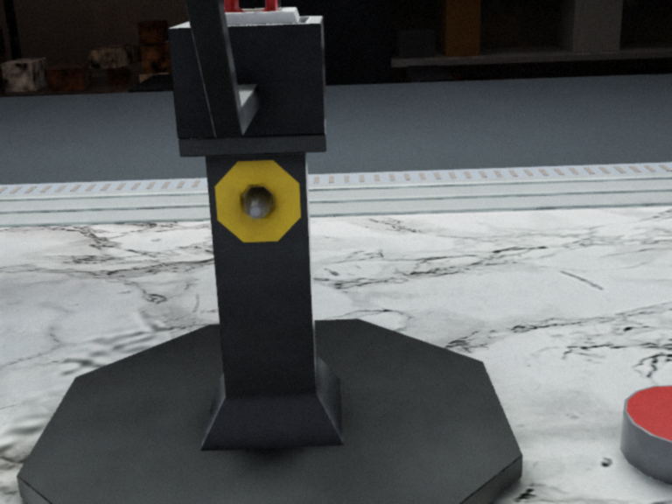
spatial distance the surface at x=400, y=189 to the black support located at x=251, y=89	382 millimetres
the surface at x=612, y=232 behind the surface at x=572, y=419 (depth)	192 millimetres
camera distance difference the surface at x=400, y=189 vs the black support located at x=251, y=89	376 millimetres
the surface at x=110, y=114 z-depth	923 millimetres
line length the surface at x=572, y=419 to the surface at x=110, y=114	755 millimetres
